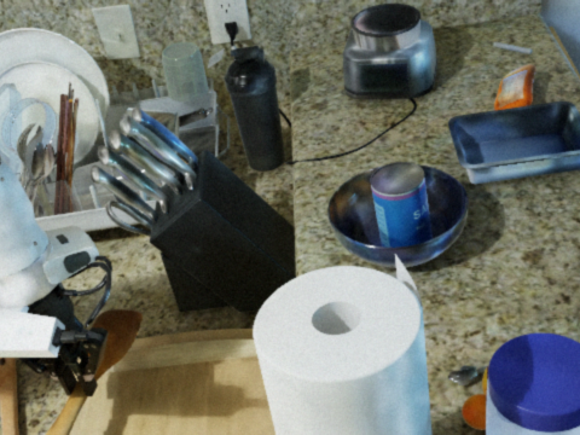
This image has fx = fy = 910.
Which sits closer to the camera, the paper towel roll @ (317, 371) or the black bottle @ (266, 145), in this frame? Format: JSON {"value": "paper towel roll"}
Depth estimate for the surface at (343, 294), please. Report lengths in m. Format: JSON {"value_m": 0.787}
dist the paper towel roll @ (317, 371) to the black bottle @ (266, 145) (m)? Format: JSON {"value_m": 0.950}
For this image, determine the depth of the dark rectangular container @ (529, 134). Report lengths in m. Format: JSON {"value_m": 1.427}
